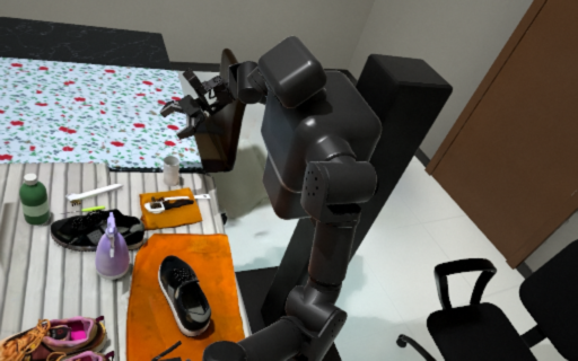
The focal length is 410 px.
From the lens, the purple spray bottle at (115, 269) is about 108 cm away.
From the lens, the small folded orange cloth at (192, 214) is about 134 cm away.
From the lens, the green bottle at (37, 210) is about 113 cm away.
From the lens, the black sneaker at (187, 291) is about 111 cm away.
